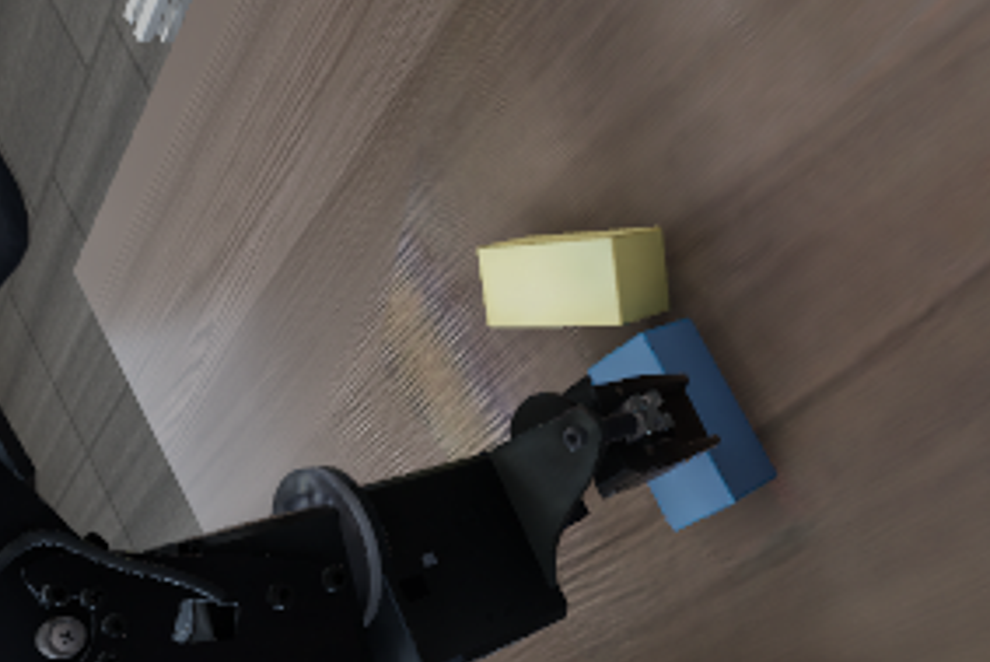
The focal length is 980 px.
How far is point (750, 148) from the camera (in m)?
0.297
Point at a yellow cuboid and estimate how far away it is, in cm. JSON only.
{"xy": [585, 274], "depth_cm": 31.4}
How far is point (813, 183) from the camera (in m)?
0.287
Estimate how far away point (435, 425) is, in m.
0.427
